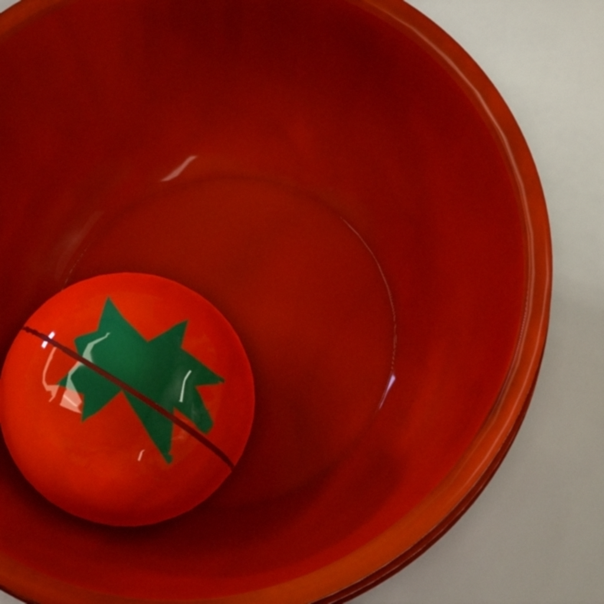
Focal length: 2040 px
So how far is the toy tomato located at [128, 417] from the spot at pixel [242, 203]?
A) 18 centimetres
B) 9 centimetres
B)
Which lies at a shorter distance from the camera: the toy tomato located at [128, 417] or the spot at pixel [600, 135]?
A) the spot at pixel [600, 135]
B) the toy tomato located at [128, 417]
B)
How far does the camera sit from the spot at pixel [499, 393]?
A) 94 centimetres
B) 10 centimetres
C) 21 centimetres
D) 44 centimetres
D)
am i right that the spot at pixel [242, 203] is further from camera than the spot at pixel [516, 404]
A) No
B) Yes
B)
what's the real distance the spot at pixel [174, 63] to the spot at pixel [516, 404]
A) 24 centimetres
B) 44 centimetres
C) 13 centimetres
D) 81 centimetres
C)
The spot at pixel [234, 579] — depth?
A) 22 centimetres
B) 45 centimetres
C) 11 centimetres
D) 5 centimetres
B)
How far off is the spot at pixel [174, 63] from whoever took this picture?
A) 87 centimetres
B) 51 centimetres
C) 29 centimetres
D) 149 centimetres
B)
